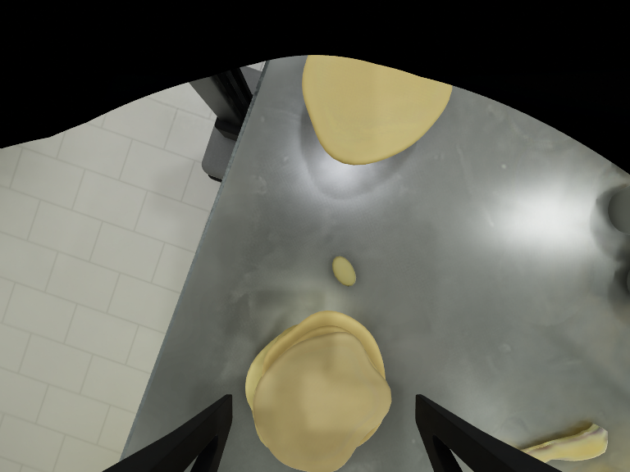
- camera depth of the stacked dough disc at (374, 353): 5 in
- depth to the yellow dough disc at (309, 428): 4 in
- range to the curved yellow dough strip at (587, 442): 5 in
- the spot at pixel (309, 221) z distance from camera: 5 in
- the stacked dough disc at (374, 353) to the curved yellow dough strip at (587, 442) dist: 6 in
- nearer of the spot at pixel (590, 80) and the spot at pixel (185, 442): the spot at pixel (590, 80)
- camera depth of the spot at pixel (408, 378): 5 in
